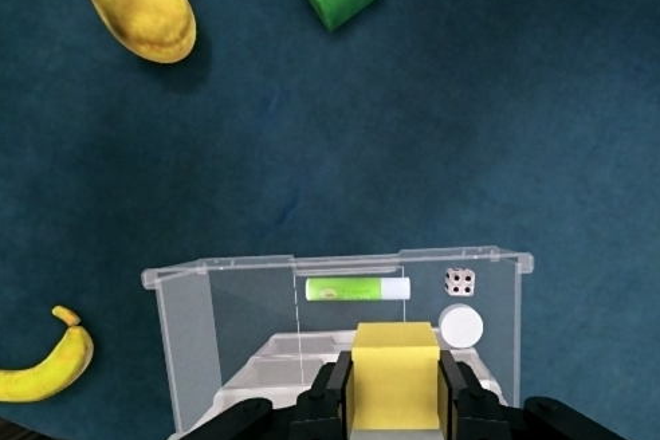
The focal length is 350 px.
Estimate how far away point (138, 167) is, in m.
0.36
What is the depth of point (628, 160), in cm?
35.7
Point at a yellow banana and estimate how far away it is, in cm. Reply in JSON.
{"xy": [23, 381], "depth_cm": 36.5}
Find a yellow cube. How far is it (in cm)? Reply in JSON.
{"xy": [393, 385], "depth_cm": 13.9}
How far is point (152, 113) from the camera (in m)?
0.35
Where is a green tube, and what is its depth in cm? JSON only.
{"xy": [346, 291], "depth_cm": 22.9}
